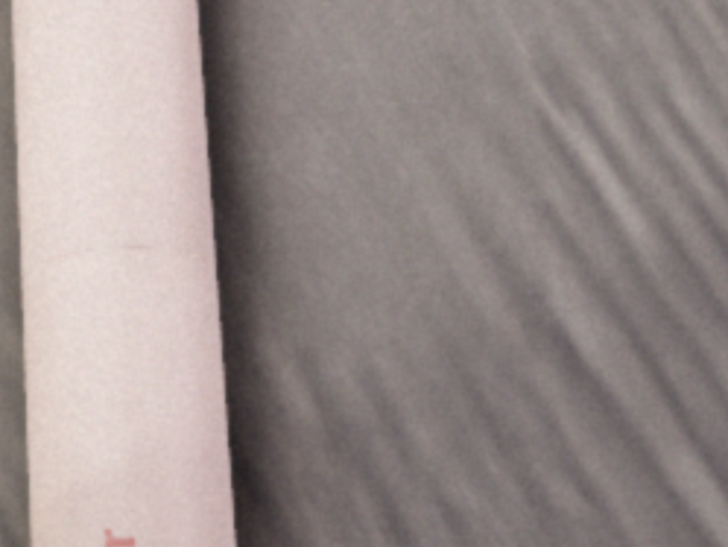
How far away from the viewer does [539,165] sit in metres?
0.138

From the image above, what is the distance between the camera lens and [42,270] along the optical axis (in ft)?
0.388

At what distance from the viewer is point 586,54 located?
5.56 inches

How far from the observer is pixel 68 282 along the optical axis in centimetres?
11.7

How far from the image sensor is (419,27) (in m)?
0.140

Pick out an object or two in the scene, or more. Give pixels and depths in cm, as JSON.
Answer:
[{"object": "pink thin stick", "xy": [144, 431], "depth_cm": 11.3}]

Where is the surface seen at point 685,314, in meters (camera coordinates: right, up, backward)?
(0.021, -0.003, -0.136)

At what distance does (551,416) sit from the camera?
132 mm

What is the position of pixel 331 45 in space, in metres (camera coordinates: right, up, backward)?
(-0.002, 0.016, -0.138)

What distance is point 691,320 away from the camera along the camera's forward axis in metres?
0.136

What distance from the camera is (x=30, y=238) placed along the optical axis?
120mm
